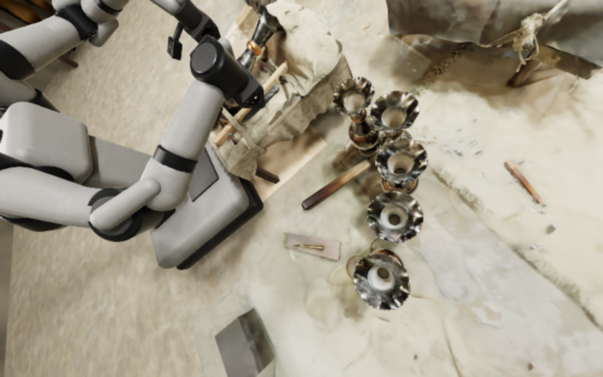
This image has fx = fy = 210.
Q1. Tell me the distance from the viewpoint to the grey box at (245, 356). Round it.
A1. roughly 69 centimeters

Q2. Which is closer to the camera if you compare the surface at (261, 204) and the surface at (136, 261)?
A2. the surface at (261, 204)

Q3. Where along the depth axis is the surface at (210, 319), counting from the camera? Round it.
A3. roughly 89 centimeters

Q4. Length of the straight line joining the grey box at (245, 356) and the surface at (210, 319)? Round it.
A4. roughly 29 centimeters

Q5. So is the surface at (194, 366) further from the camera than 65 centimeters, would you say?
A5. yep

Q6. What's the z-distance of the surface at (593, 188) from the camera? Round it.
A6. roughly 51 centimeters

